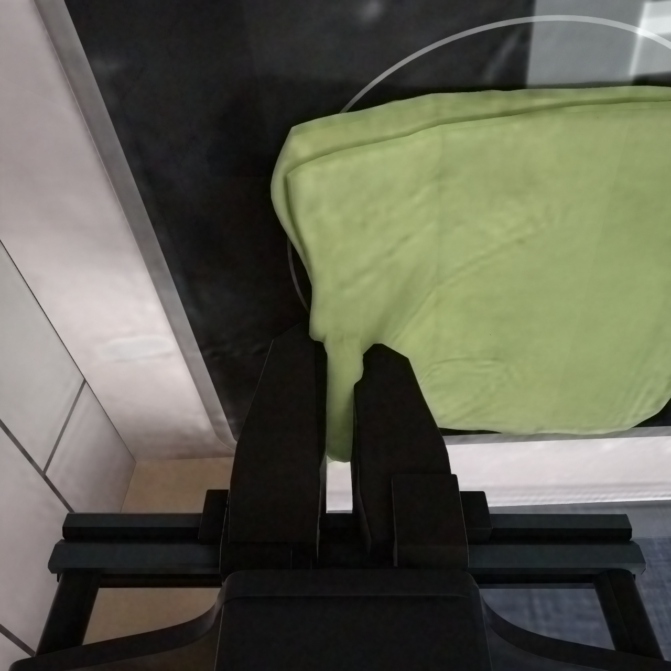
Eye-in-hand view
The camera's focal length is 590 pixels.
[INFO] viewer distance to the spot at column 547, row 146 (inches): 4.7
[INFO] farther from lens, the spot at column 263, row 479 or the spot at column 486, row 323: spot at column 486, row 323
[INFO] the spot at column 227, row 434 distance from lens (inches): 7.9
[INFO] camera-to-spot at column 546, row 309 distance (inches): 5.9
[INFO] Distance (the spot at column 546, row 309, the spot at column 263, row 479) (inches): 3.5
